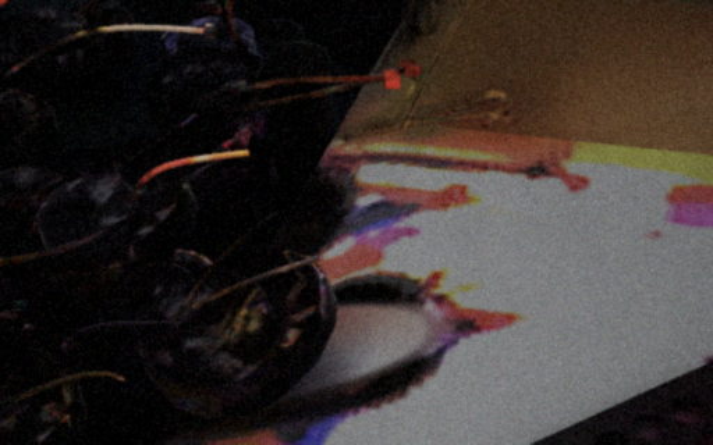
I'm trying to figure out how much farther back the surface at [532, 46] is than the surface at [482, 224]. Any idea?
153 millimeters more distance.
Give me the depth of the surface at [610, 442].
The surface at [610, 442] sits about 629 millimeters away.
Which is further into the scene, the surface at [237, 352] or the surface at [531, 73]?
That's the surface at [531, 73].
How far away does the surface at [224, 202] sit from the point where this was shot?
Roughly 796 millimeters.
